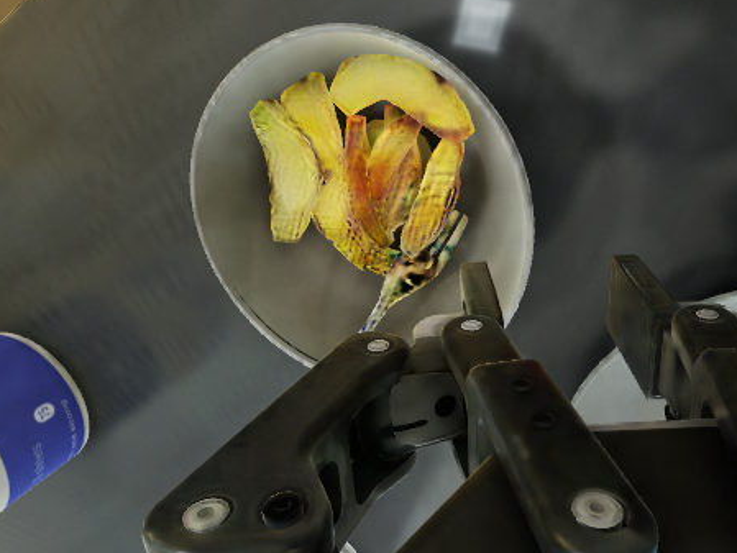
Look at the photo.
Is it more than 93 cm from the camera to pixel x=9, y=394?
no
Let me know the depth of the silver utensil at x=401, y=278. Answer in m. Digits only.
0.272
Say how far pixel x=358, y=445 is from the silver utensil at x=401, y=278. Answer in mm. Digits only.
148
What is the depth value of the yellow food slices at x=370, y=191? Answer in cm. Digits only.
27.2
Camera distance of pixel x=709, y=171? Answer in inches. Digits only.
9.4
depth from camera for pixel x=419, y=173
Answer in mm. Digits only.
262
